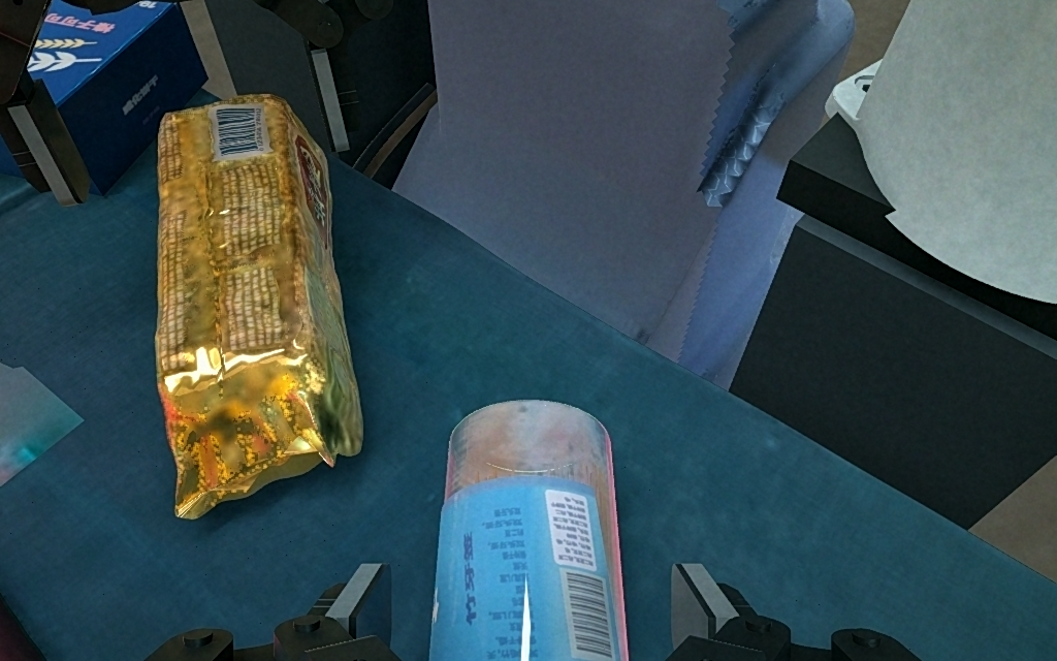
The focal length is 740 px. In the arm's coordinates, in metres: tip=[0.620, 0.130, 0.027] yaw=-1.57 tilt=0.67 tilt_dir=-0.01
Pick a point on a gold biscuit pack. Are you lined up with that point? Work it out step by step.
Gold biscuit pack: at (241, 410)
Going straight down, the gripper lands at: (530, 628)
Error right in the picture ≈ -0.089 m
Error up in the picture ≈ 0.059 m
Picture right, in the arm's axes = (cos(yaw), sin(yaw)) = (cos(-1.57), sin(-1.57)) = (0.001, -1.000)
Picture up, in the arm's axes = (-sin(yaw), cos(yaw)) = (1.000, 0.001)
Move = error right × picture right + error up × picture up = -0.089 × (0.001, -1.000) + 0.059 × (1.000, 0.001) = (0.059, 0.089) m
Goal = tip + move = (0.620, 0.130) + (0.059, 0.089) = (0.679, 0.219) m
Length of the move = √(0.059² + 0.089²) = 0.107 m
Lined up (within 0.02 m)? 0.107 ≥ 0.02, so no
